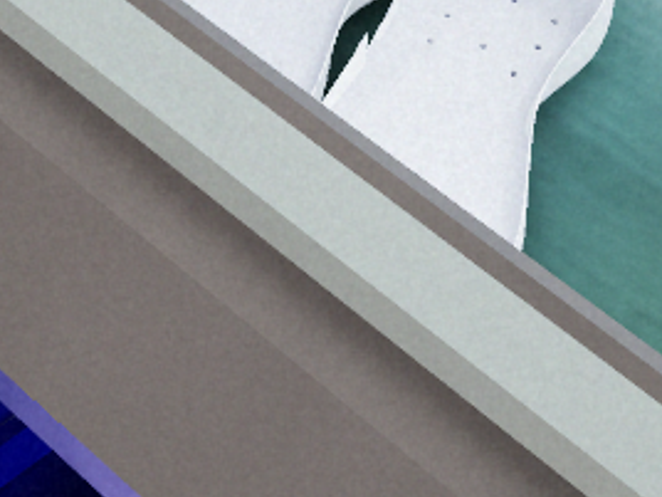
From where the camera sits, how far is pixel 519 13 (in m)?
0.943

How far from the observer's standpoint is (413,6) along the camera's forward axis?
935mm

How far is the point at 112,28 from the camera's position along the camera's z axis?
50.4 centimetres

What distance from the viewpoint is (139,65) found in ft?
1.629

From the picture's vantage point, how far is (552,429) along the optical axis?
1.437 feet

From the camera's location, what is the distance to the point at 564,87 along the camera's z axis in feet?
3.071

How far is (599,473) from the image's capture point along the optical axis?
0.434m

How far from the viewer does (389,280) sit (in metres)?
0.459
